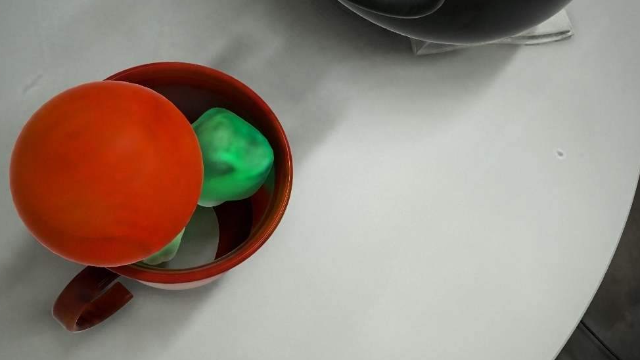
### How far away from the viewer does the spot at x=260, y=209 sit?
~241 mm.

### Let me know the depth of the orange ball @ x=71, y=169.
~138 mm.

### Please tell me the depth of the spot at x=599, y=177 as seen from the camera.
~345 mm.

### Judging by depth only, is the spot at x=254, y=313 nearer to the viewer than the spot at x=328, y=6? (Y/N)
Y.

### Please report the distance between the lens and the spot at x=251, y=213.
~271 mm.

### Find the depth of the spot at x=476, y=324.
~286 mm.

### Judging from the image, how far is the spot at x=599, y=177 from the orange ball @ x=71, y=169?
~341 mm.

